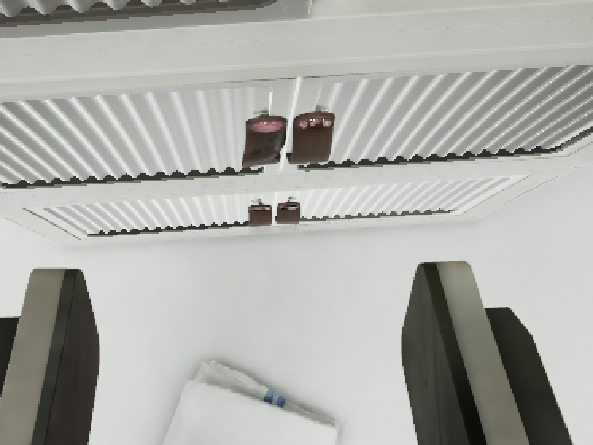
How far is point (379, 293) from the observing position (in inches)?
32.37

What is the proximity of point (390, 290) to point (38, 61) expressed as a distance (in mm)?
602

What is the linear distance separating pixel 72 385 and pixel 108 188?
0.431 metres

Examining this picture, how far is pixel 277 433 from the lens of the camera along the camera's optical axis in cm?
77.2

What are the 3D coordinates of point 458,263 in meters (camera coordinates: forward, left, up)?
(0.105, -0.022, -0.006)

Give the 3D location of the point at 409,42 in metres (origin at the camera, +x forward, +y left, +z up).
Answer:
(0.283, -0.041, 0.066)

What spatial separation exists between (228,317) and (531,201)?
1.163 ft

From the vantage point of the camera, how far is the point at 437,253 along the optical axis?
2.731ft

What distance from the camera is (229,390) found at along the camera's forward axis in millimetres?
772

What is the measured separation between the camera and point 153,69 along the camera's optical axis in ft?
0.944

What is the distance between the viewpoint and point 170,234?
0.775 meters

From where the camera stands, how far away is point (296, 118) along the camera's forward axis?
371mm

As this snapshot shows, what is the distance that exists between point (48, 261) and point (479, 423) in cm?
77.6

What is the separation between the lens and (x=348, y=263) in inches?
32.48

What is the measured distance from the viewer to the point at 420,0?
25.7 cm

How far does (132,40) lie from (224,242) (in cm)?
56.9

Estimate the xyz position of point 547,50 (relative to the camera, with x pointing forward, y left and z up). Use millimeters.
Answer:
(307, -98, 68)
